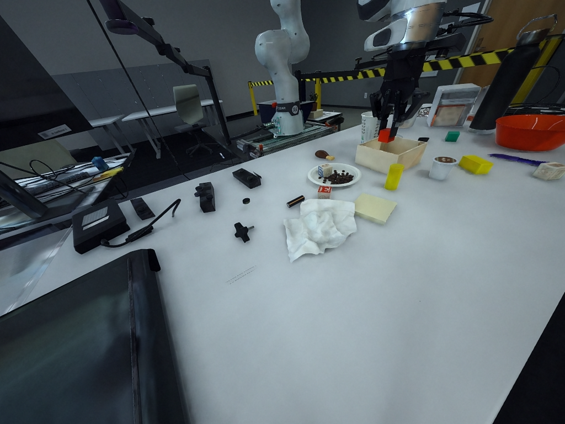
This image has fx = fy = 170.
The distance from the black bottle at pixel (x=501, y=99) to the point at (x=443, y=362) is 85.0 cm.
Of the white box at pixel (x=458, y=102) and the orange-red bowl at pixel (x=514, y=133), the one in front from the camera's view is the orange-red bowl.
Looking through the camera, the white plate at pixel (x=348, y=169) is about 52.8 cm away.
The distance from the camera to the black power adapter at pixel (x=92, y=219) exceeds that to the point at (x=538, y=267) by 19.7 cm.
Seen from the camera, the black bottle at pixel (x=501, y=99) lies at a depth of 56.2 cm.
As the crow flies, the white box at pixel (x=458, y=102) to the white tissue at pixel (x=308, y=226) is 85.0 cm.
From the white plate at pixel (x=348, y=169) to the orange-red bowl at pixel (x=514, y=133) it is 47.1 cm.
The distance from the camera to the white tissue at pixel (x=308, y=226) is 35.9 cm.
